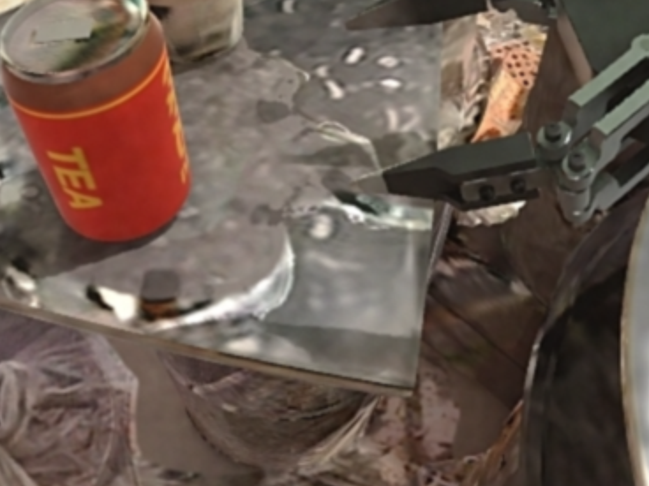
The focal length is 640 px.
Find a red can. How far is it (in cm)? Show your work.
Location: (94, 155)
Edges: (21, 127), (174, 96)
Size in pixels = √((174 - 21)² + (127 - 96)²) = 156 px
Physical size ≈ 6.1 cm
Depth = focal length × physical size / size in pixels = 640 × 6.1 / 156 = 25.0 cm
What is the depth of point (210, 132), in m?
0.33
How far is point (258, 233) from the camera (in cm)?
28.8
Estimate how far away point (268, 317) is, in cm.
26.2
